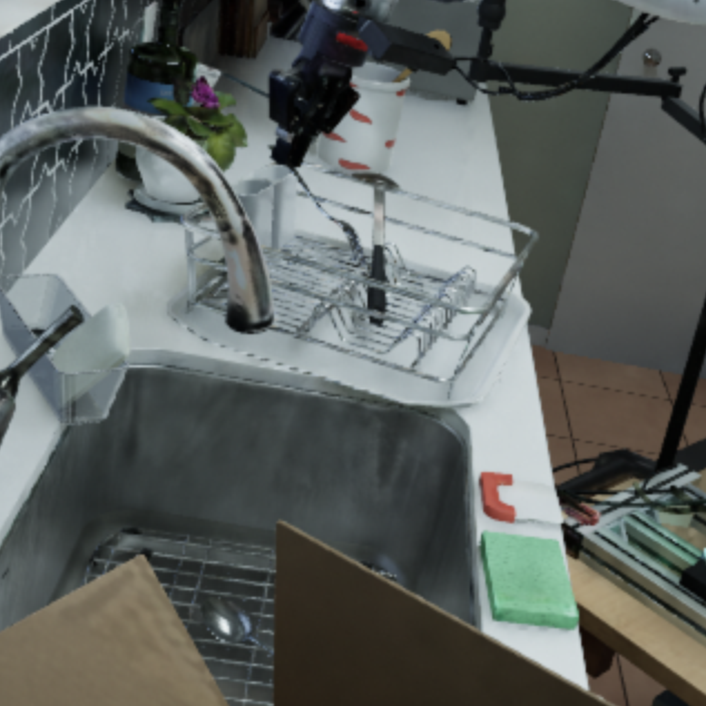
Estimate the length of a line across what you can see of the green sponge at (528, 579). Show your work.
True size ~ 7.9 cm
Endpoints: (485, 575), (569, 584)
Size in the image = sqrt((569 - 485)**2 + (584 - 575)**2) = 84 px
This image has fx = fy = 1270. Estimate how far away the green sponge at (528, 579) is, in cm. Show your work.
Distance = focal length * true size / size in the image = 1270 * 7.9 / 84 = 119.4 cm
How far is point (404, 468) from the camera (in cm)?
150.6
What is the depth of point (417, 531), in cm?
150.6
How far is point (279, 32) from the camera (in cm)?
302.0
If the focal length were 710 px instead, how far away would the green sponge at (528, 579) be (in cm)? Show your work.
Distance = focal length * true size / size in the image = 710 * 7.9 / 84 = 66.8 cm
